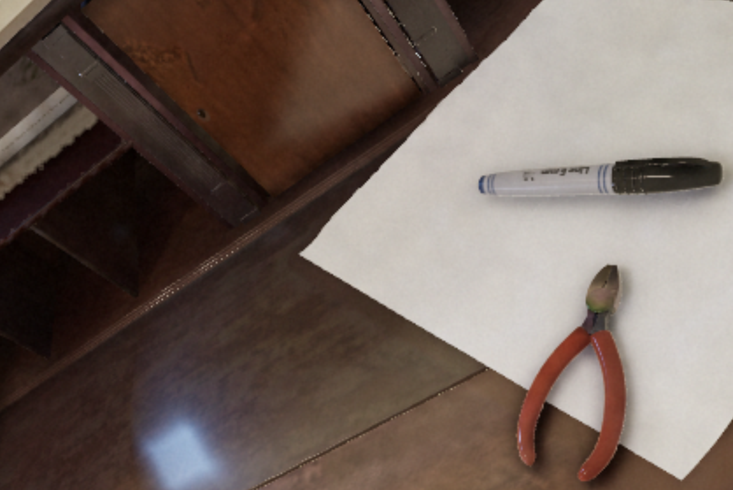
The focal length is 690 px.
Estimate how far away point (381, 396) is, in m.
0.437
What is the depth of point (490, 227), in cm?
45.1
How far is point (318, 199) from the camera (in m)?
0.577
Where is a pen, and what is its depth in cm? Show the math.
Pixel: (588, 180)
Edge pixels: (478, 182), (611, 179)
Size in the image = sqrt((611 - 478)^2 + (182 - 179)^2) = 133 px
True size ≈ 8.3 cm
Distance from the camera = focal length * true size / size in the image = 690 * 8.3 / 133 = 43.1 cm
